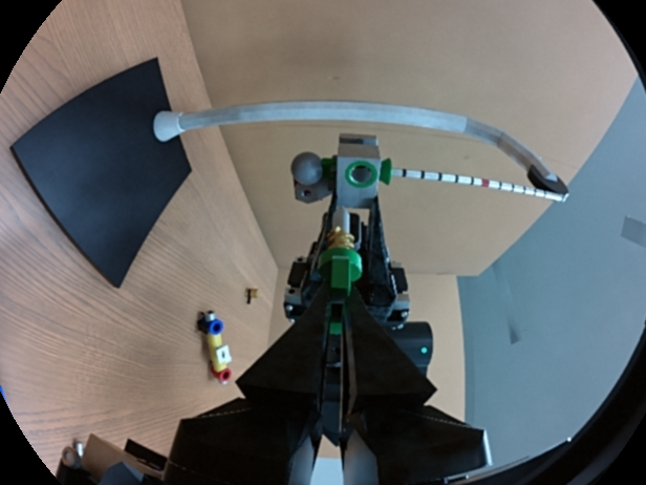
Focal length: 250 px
Input: Of the cylinder at (220, 359) and the stand at (109, 155), which has the smaller depth?
Output: It looks like the stand is nearer.
Input: Of the point at (159, 176) and the wing screw at (341, 241), which has the smaller depth?
Output: It looks like the wing screw at (341, 241) is nearer.
Input: Of the clamp at (351, 152) and the point at (254, 206), which has the smaller depth?
Output: It looks like the clamp at (351, 152) is nearer.
Input: Of the point at (72, 314) and the point at (450, 372), which has the smaller depth?
Output: It looks like the point at (72, 314) is nearer.
